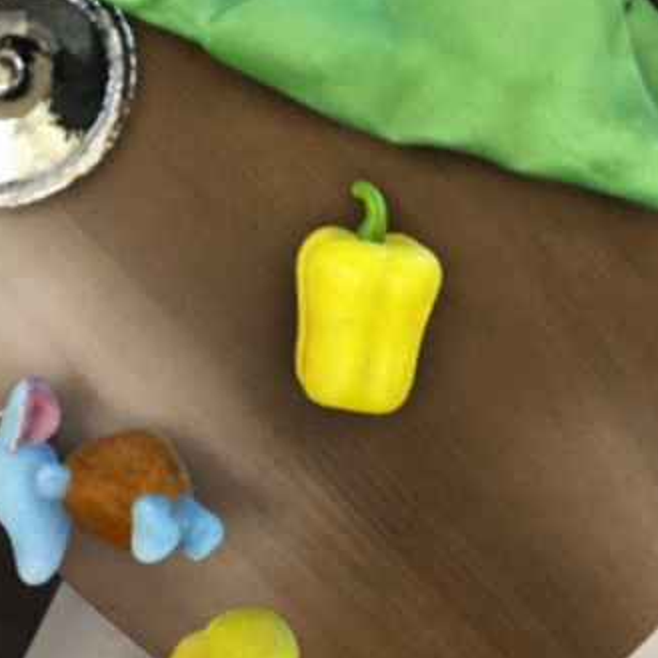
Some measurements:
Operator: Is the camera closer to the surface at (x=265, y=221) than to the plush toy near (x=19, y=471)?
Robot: No
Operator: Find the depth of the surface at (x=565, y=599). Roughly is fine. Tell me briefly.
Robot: Somewhere near 27 centimeters.
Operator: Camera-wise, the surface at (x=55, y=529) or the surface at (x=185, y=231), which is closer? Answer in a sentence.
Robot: The surface at (x=55, y=529) is closer.
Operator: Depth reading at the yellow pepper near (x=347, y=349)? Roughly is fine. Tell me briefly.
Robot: 20 centimeters, roughly.
